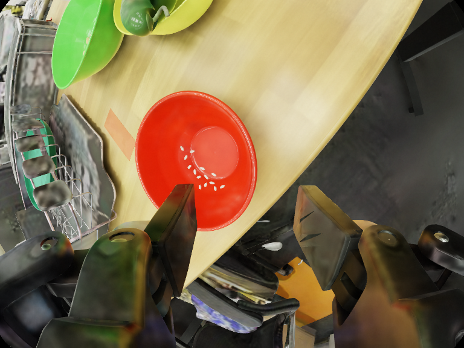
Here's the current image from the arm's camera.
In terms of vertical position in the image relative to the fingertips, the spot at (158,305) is further down.
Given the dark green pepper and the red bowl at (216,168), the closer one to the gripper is the red bowl.
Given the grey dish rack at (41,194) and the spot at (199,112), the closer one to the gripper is the spot at (199,112).
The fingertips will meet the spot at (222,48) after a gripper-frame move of 0.6 inches left, 4.0 inches up and 4.4 inches forward.
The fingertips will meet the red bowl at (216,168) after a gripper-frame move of 0.8 inches left, 0.6 inches down and 4.4 inches forward.
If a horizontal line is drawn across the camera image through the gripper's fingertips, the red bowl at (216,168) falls above it.
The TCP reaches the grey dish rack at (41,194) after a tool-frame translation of 9.2 inches left, 1.3 inches down and 2.7 inches forward.
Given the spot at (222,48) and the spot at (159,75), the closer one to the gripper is the spot at (222,48).
